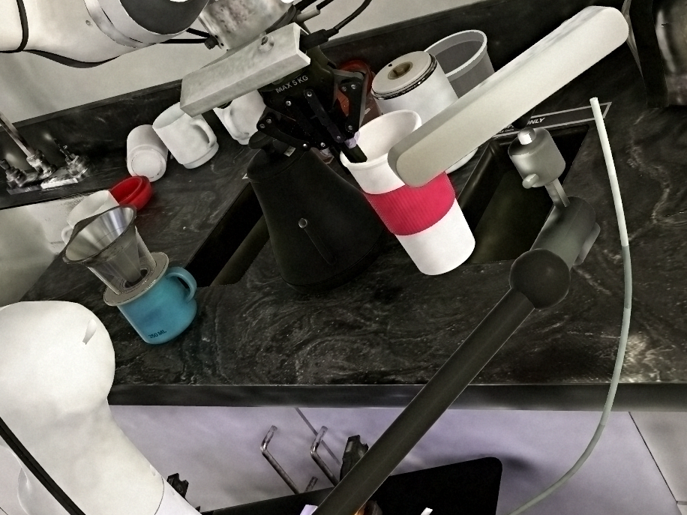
the coffee dripper located at (x=147, y=270) z distance from camera: 139 centimeters
range to the surface at (x=681, y=338): 97 centimeters
depth of the faucet located at (x=25, y=145): 212 centimeters
the surface at (x=304, y=471) compared to the surface at (x=97, y=115), nearer: the surface at (x=304, y=471)
the black gooseneck kettle located at (x=316, y=201) camera range: 129 centimeters
distance from camera to the surface at (x=580, y=430): 107 centimeters
3D distance between the faucet located at (x=25, y=145) and the coffee dripper located at (x=147, y=270): 85 centimeters
